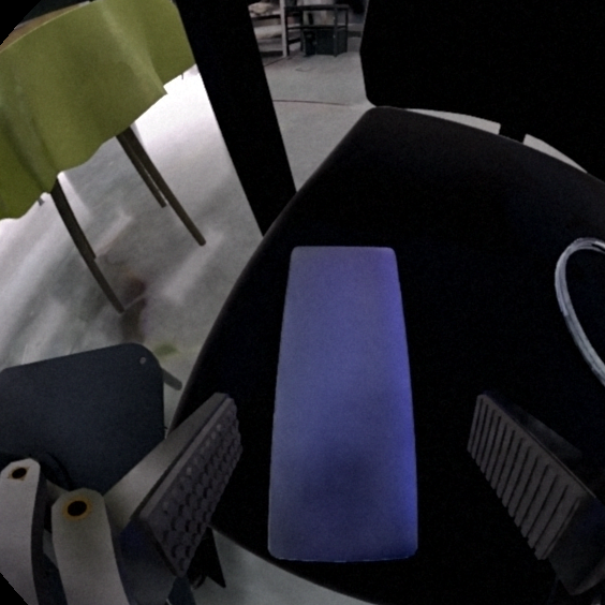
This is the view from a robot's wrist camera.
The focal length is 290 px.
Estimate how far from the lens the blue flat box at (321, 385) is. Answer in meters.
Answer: 0.116 m.
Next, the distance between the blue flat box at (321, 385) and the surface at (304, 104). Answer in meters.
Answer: 1.816 m.
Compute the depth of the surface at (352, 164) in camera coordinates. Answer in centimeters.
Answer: 23.0 cm.
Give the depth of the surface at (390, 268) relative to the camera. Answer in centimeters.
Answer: 14.5 cm.
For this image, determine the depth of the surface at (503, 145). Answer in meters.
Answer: 0.256 m.
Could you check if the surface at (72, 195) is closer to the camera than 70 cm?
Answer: Nope.
